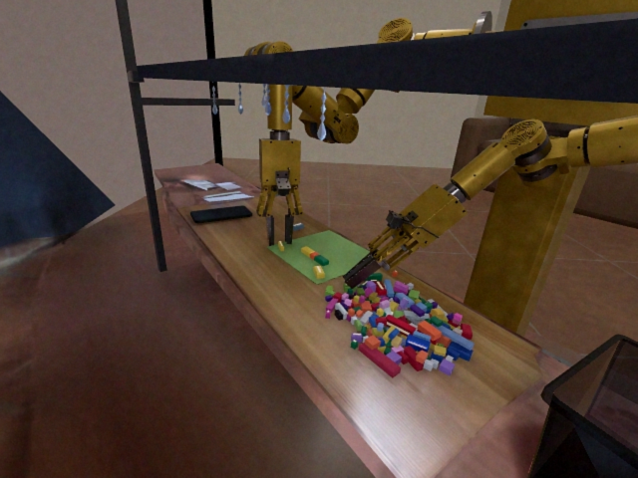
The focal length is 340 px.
Between the black slab at column 215, row 214 and the green rectangular sheet at column 333, row 246, the distance is 354 millimeters.
Between the spot at pixel column 542, row 207 and the spot at pixel column 501, row 454, the distance is 637 millimeters.
Between the spot at pixel column 564, row 121 and the spot at pixel column 601, row 5, the distance is 214 millimeters.
Between the spot at pixel column 523, row 288 and the spot at pixel column 587, row 106, the distance is 449 millimeters.
